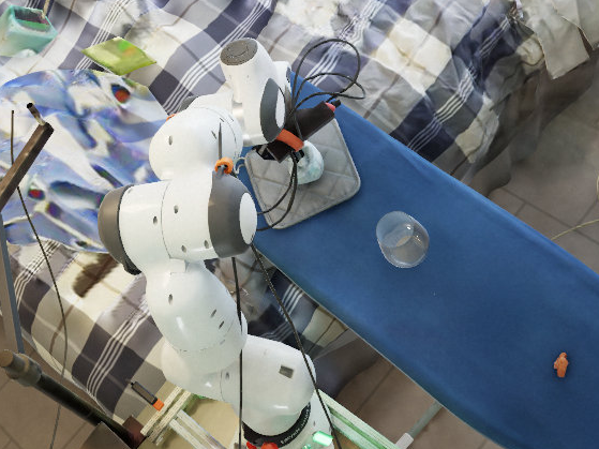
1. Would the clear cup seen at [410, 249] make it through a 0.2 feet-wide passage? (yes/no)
no
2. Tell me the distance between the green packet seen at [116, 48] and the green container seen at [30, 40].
roughly 1.0 feet
